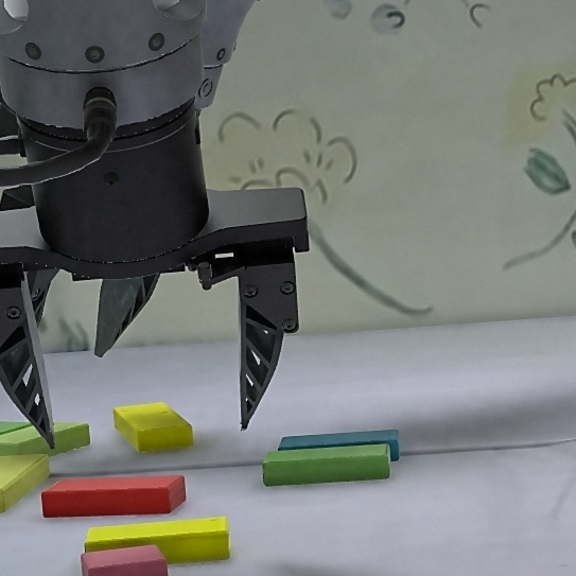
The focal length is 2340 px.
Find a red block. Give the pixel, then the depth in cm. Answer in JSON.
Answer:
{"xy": [54, 501], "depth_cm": 108.9}

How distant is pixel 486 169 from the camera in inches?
65.53

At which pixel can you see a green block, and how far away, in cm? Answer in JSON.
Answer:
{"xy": [376, 467], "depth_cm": 112.0}

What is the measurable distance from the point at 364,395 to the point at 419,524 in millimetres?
372

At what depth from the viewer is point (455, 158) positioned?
5.460 feet

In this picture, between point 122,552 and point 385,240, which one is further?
point 385,240

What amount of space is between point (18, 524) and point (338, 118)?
64.6 cm

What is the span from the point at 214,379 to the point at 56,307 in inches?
9.26

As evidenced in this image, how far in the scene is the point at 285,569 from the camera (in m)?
0.95

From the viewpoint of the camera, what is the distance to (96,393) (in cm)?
147.8

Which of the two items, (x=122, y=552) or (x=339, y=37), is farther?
(x=339, y=37)

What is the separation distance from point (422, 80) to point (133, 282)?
1.485 feet

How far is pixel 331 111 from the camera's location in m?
1.67

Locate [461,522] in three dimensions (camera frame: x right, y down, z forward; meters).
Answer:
(0.075, 0.101, 1.012)

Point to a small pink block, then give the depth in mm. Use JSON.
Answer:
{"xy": [110, 566], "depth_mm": 930}

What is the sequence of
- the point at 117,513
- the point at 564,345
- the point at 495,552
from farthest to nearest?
the point at 564,345
the point at 117,513
the point at 495,552

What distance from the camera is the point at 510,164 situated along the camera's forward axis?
65.48 inches

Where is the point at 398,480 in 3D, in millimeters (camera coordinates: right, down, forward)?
(53, 92, 1118)

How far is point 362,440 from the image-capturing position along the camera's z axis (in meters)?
1.17

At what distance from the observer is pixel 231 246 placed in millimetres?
913
